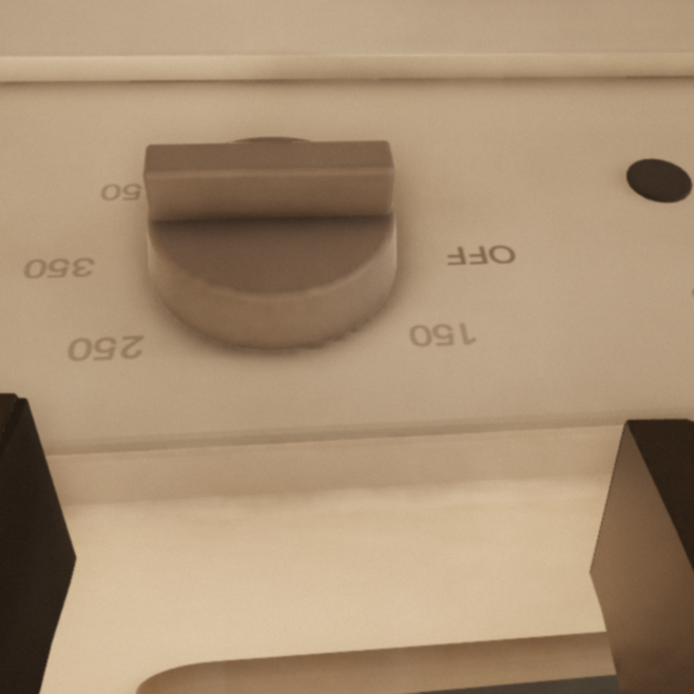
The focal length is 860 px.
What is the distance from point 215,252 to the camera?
120 mm

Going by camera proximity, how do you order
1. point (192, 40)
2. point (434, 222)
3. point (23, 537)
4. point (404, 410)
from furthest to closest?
point (192, 40) > point (434, 222) > point (404, 410) > point (23, 537)

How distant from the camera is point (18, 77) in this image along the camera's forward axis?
16.2cm

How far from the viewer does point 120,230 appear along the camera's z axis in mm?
138

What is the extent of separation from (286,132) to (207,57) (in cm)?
2.2

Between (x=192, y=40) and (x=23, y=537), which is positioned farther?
(x=192, y=40)

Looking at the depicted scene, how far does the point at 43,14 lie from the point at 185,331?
0.085 meters

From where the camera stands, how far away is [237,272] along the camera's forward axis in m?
0.118

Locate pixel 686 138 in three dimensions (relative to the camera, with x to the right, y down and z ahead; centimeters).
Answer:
(6.4, -3.9, 16.0)

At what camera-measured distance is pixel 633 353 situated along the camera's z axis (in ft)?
0.410

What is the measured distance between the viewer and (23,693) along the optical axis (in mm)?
75

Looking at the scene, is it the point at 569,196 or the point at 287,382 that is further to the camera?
the point at 569,196

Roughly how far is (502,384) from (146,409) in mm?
49

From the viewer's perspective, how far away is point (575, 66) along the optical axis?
0.170 meters

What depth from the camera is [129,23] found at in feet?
0.553

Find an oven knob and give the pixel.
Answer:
(264, 273)

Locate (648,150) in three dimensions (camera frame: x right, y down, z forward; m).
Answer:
(0.055, -0.036, 0.157)
